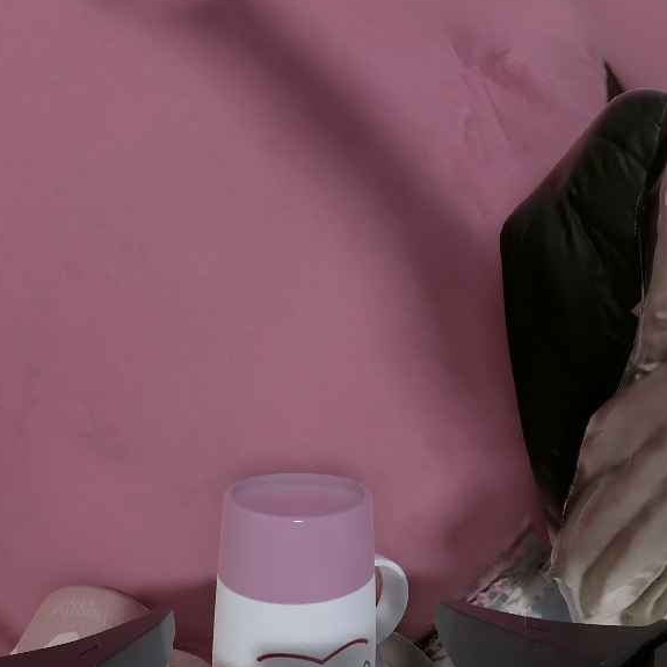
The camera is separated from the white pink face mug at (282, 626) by 130 mm.
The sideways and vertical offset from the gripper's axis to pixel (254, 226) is 20 mm to the left and 144 mm up.
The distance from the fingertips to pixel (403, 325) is 141 mm.
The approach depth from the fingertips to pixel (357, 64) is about 82 mm.
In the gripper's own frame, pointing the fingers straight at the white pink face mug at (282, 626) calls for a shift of 8 mm to the left and 17 mm down.
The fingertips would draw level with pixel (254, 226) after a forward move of 81 mm.
